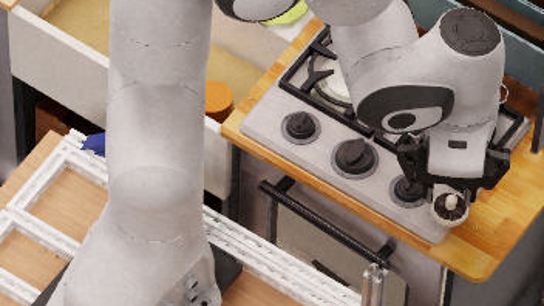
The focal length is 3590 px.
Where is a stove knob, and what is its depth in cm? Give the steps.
Location: (353, 150)
Endpoints: (335, 163), (372, 151)
Span in pixels = √((372 - 335)² + (163 - 151)²) = 39 px
Physical span ≈ 4.8 cm
Depth = focal length · physical span / span in pixels = 3590 · 4.8 / 39 = 441.8 cm
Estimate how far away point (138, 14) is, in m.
3.793
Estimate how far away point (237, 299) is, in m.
4.293
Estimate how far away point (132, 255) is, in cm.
417.0
